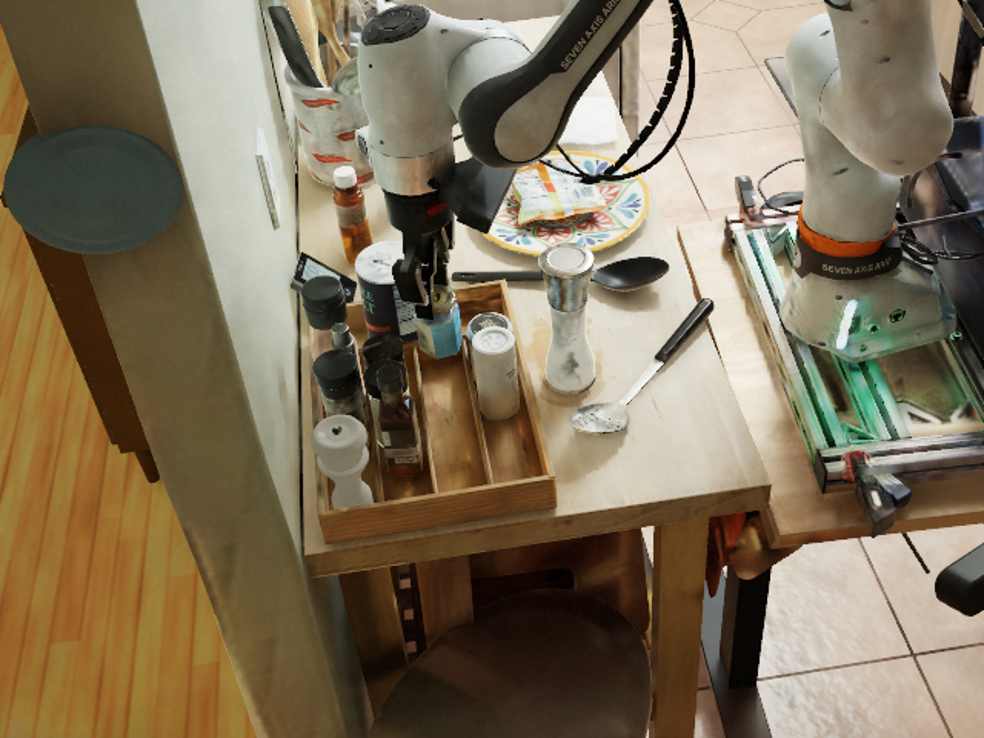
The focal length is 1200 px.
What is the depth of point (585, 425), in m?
1.435
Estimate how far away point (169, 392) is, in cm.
114.0
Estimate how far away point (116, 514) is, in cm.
264.5
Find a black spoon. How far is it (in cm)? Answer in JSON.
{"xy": [621, 274], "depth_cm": 165.6}
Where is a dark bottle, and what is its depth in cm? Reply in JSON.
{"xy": [395, 437], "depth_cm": 135.8}
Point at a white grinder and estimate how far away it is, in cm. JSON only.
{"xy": [343, 449], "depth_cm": 126.9}
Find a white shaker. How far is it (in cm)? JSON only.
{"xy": [501, 397], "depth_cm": 143.2}
